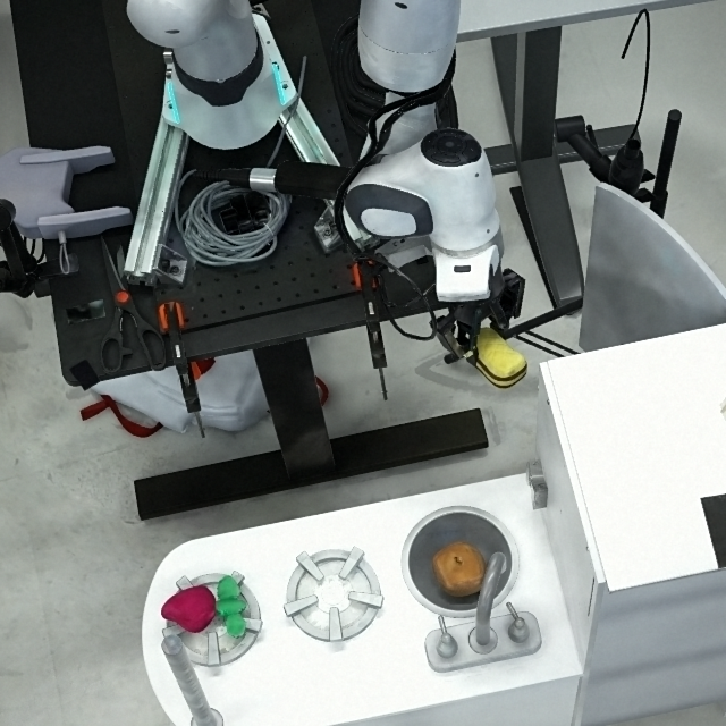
(1) How far from the camera would you say the brown round plushy at (450, 571) is?
Solution: It's about 2.44 meters away.
(2) How far off is the yellow plushy at (494, 353) from whoever took this picture?
Solution: Depth: 2.25 meters.
(3) Tell me how far into the scene the grey pronged block at (38, 182) sits, measured from the camera.
Solution: Somewhere near 2.41 meters.
(4) distance from camera to the coiled grey cable at (194, 222)?
Solution: 2.37 meters.
(5) How far back from the lens is the pink plushy at (195, 604)?
Solution: Its depth is about 2.37 meters.
(6) The surface at (326, 465) or the surface at (644, 576): which one is farther away from the camera?
Solution: Looks like the surface at (326, 465).
(7) What depth does the camera see the surface at (648, 216) at?
Solution: Maybe 2.17 meters.
(8) Depth of the surface at (473, 145) from the viewer?
Solution: Roughly 2.04 meters.
